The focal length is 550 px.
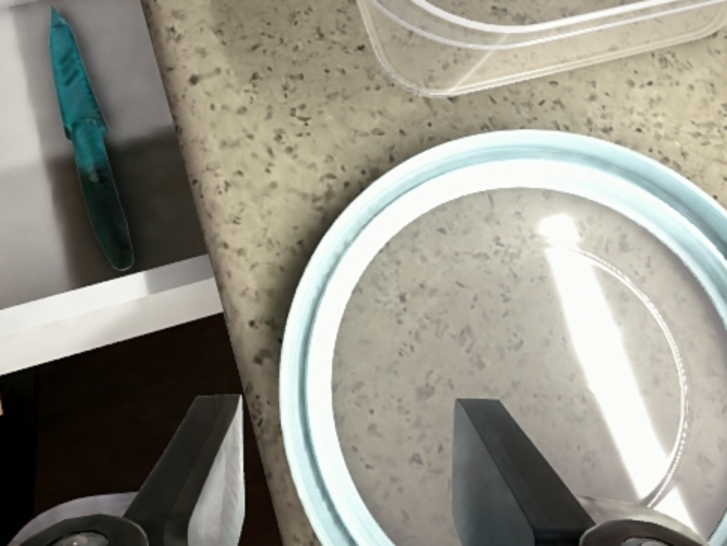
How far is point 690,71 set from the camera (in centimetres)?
24.9

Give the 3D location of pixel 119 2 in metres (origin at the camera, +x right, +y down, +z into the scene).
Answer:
(-0.168, -0.186, 0.370)

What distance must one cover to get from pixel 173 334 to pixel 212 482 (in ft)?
3.375

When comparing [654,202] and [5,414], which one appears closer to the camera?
[654,202]

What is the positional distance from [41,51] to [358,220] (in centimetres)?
28.7

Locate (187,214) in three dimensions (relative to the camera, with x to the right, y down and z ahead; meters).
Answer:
(-0.112, -0.037, 0.342)

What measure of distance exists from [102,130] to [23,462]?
2.613 feet

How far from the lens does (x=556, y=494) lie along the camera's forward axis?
6.3 centimetres

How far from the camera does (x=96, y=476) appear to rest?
3.152 feet

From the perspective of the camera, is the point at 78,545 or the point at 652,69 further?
the point at 652,69

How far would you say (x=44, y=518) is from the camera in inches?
2.30

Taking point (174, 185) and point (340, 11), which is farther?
point (174, 185)

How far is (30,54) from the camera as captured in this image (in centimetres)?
35.4

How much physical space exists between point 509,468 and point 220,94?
19.7 centimetres

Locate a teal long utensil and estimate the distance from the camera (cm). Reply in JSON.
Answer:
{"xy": [104, 214], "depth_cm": 32.1}

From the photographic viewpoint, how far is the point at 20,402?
2.992ft

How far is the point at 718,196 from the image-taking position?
0.237 m

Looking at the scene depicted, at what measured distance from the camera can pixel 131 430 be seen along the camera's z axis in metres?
0.984
